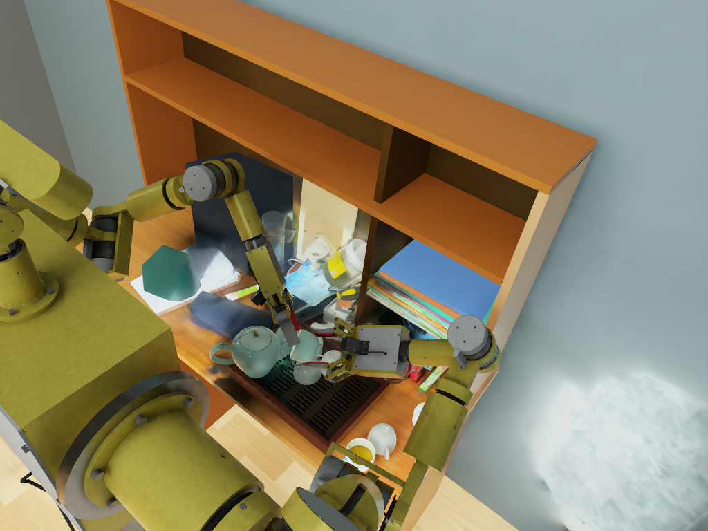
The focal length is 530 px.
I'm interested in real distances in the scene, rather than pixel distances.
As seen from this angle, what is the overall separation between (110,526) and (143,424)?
0.787 feet

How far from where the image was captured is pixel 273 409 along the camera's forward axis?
1.198m

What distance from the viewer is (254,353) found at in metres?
1.157

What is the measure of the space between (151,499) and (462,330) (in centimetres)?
51.3

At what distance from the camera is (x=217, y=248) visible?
1.537 metres

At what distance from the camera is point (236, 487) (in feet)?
1.626

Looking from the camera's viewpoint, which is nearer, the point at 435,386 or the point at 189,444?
the point at 189,444

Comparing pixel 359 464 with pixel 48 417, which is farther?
pixel 359 464

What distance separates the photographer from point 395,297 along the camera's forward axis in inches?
46.10

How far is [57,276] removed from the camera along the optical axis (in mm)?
605

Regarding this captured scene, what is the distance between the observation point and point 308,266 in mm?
1488

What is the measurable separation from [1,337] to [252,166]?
0.947m

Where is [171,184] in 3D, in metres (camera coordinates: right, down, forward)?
(-0.341, -0.150, 0.985)

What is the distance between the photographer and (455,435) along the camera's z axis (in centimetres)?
80.7

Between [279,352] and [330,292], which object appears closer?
[279,352]

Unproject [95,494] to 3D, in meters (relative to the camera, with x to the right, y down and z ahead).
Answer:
(-0.258, 0.228, 0.525)

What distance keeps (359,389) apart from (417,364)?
1.063 feet
